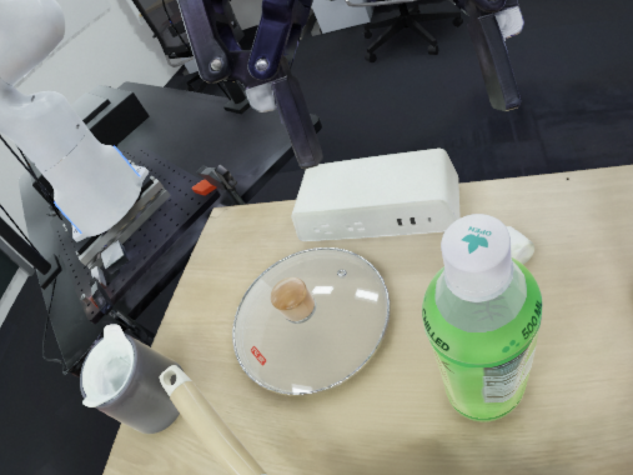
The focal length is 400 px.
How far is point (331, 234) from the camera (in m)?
0.453
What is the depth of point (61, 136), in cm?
51.9
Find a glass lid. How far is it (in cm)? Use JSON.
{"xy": [306, 305], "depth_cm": 35.8}
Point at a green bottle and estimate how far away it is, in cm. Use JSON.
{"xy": [478, 379], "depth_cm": 19.4}
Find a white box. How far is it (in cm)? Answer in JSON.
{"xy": [347, 213], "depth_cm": 41.9}
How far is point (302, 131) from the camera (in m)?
0.154
